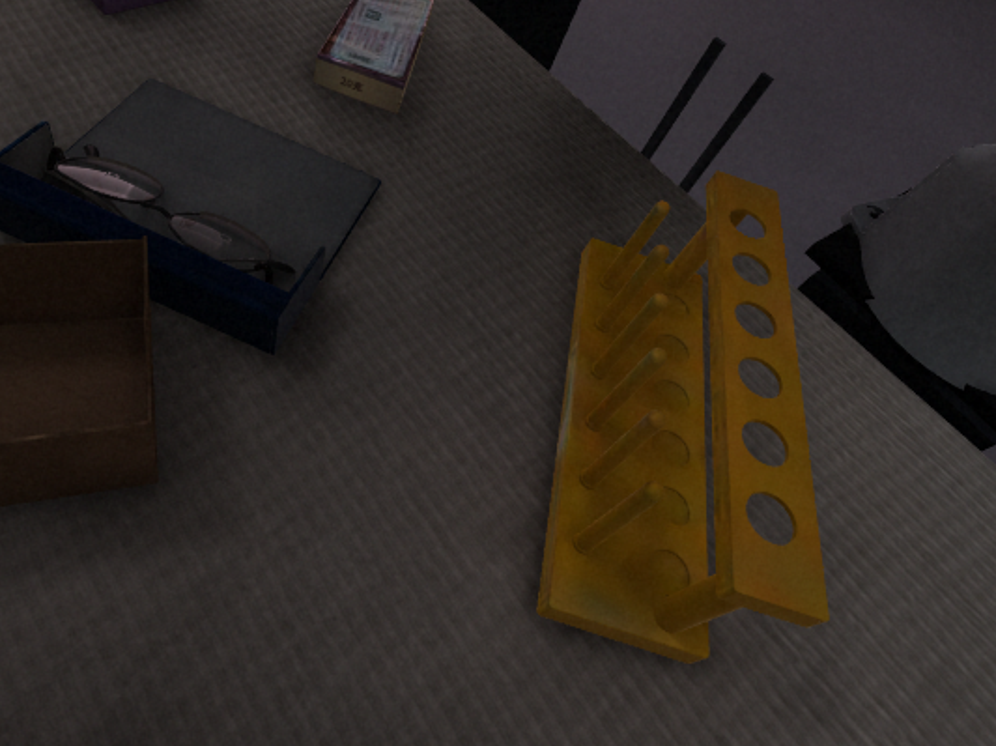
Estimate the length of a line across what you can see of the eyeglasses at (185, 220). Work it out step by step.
Real size ≈ 13.4 cm
Edge pixels: (50, 153), (293, 274)
Apparent size = sqrt((293 - 50)^2 + (274 - 153)^2) = 271 px
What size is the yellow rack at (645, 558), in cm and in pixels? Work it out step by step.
Real size ≈ 20.1 cm
Edge pixels: (636, 230), (689, 663)
Apparent size = sqrt((689 - 636)^2 + (663 - 230)^2) = 436 px
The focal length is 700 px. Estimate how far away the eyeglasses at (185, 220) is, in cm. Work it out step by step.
Depth = focal length * real size / apparent size = 700 * 13.4 / 271 = 34.6 cm
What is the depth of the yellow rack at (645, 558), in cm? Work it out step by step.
Depth = focal length * real size / apparent size = 700 * 20.1 / 436 = 32.3 cm
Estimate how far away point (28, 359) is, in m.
0.305
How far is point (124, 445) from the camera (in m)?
0.254
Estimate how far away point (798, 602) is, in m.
0.229
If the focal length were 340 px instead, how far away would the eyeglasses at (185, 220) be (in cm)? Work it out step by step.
Depth = focal length * real size / apparent size = 340 * 13.4 / 271 = 16.8 cm
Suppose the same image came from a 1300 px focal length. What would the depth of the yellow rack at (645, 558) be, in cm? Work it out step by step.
Depth = focal length * real size / apparent size = 1300 * 20.1 / 436 = 59.9 cm
